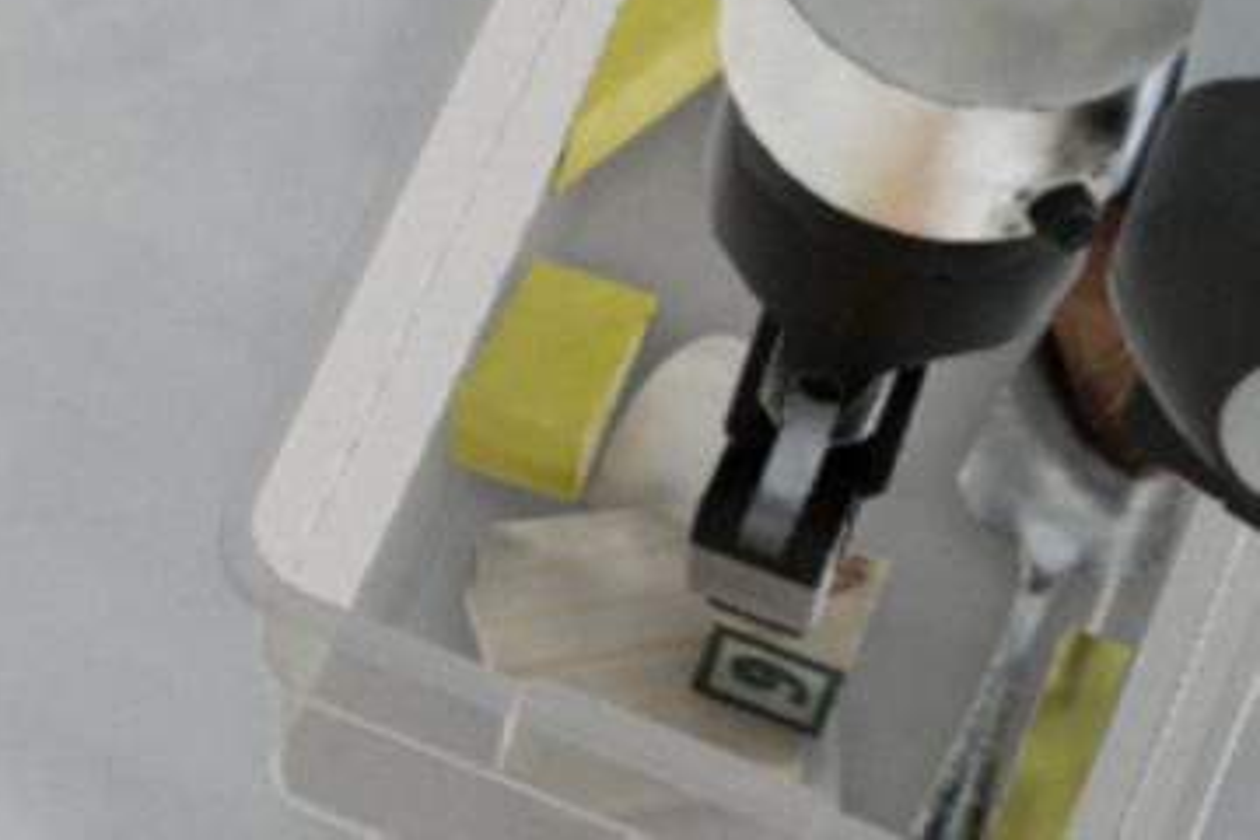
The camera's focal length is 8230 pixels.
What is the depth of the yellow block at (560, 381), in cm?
184.2
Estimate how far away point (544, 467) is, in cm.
176.5
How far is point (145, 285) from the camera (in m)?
1.800
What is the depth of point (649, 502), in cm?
177.3
